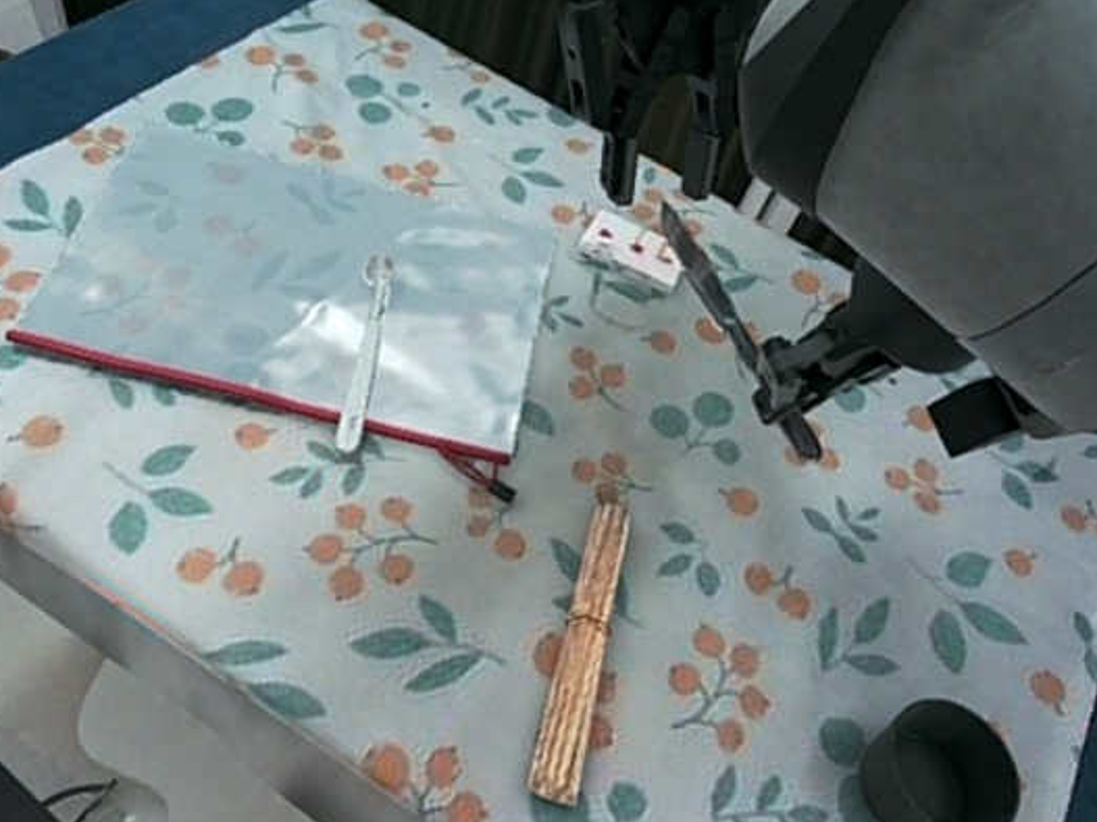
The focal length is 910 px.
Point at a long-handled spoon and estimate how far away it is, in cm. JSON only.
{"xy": [361, 379], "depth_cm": 61.5}
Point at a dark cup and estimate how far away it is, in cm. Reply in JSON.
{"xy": [912, 773], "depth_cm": 54.2}
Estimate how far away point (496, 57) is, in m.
1.08
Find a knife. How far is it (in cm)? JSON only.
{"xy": [673, 227], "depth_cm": 61.8}
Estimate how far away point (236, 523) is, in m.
0.55
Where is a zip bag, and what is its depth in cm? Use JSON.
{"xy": [144, 275], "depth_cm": 63.6}
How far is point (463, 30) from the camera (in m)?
1.07
